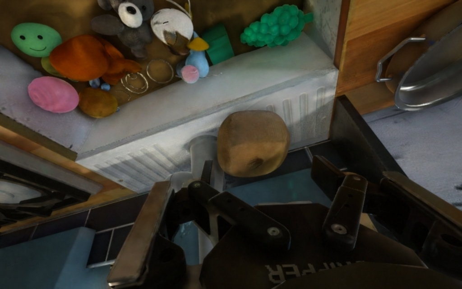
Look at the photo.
The brownish-yellow oval toy at (98, 100) right of the gripper?
no
Is the tool tip closer to the green block at (217, 36) or the orange toy at (90, 56)?
the green block
find the forward offset of the grey plush bear at (130, 33) from the fingertips along the gripper's axis
5.5 cm
Please estimate how far the green toy grapes at (279, 29) lies ahead of the gripper tips along its pointing axis.
8.2 cm
is the gripper right of the green toy grapes at (279, 29)
no
Tell me which is closer to the gripper: the point at (159, 78) or the point at (17, 144).
the point at (159, 78)
